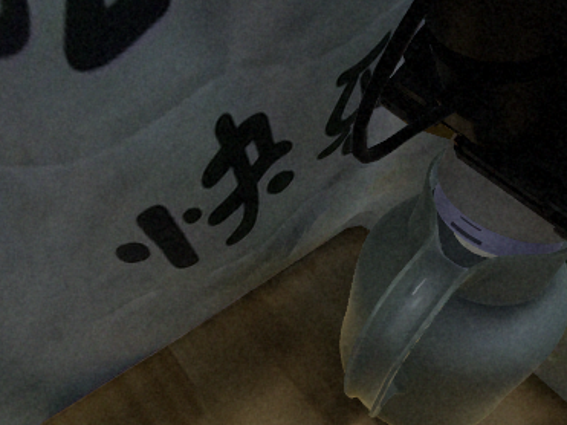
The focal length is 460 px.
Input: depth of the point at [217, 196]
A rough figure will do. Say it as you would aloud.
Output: thirty centimetres
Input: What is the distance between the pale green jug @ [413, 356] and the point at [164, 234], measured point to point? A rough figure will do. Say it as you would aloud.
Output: eighteen centimetres
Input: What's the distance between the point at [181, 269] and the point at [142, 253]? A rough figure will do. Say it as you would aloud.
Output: five centimetres
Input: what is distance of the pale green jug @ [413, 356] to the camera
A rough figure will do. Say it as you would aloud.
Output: twenty-nine centimetres
